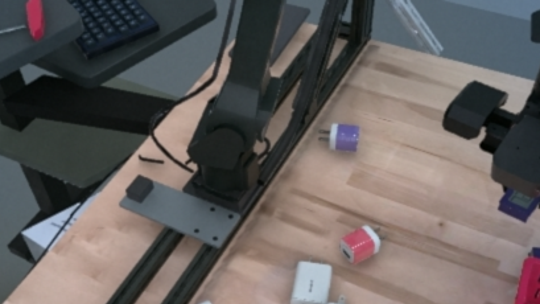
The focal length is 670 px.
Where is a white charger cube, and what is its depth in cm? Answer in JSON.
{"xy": [313, 290], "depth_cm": 71.8}
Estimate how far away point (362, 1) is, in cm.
92.9
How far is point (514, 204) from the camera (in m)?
0.679
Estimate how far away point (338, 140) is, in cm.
85.5
